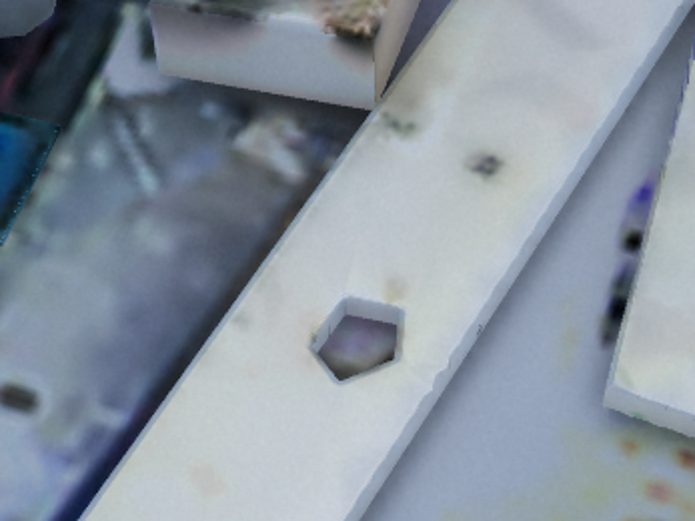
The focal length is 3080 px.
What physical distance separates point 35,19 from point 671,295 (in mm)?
207

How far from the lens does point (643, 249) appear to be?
0.91 m

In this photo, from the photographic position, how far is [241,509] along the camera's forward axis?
86.4 centimetres

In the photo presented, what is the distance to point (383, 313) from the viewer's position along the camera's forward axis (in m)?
0.90

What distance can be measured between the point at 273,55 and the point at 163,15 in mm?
35

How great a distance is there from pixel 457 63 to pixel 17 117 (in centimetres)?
13.6

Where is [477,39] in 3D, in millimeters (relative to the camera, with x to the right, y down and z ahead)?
(40, -68, 946)

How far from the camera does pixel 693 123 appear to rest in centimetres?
92.7

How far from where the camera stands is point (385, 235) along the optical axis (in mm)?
910

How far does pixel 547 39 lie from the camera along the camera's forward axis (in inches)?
37.27

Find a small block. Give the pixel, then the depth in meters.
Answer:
(229,5), 0.912 meters

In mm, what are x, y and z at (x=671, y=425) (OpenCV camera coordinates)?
(92, 47, 886)

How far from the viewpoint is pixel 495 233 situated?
2.989ft

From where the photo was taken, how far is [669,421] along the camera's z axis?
885 mm
